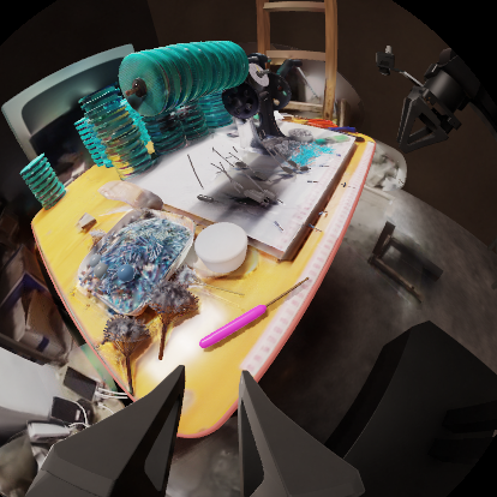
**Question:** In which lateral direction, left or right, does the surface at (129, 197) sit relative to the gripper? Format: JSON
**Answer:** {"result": "left"}

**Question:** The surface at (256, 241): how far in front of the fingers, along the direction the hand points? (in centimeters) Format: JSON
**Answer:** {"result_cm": 14.6}

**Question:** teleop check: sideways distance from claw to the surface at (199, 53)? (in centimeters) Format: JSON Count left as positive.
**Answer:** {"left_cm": 2.2}

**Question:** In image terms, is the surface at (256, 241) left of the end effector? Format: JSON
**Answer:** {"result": false}

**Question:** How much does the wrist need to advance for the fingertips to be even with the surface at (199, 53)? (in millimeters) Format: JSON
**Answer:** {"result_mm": 128}

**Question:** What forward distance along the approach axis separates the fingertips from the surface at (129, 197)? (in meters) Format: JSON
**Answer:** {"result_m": 0.214}

